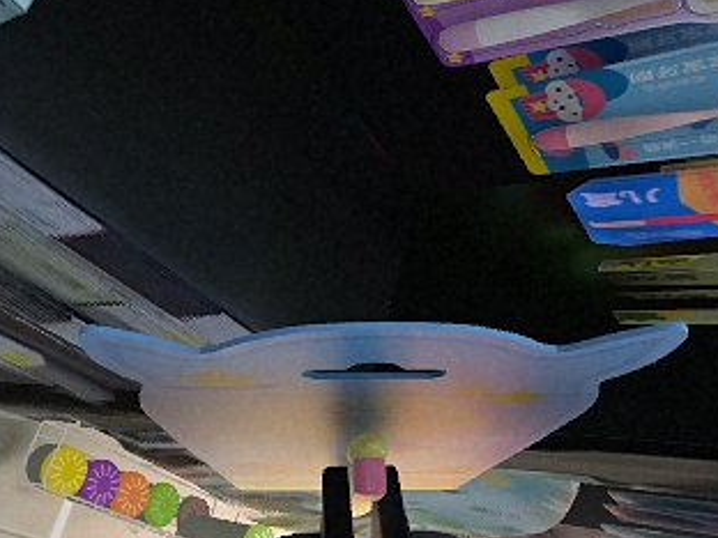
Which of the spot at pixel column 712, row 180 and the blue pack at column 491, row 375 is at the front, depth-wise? blue pack at column 491, row 375
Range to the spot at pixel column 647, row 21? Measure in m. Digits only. 0.348
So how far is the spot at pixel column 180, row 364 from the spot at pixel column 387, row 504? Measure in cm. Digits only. 7.3
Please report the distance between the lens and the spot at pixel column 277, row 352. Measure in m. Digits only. 0.106
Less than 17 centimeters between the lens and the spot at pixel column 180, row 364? Yes.
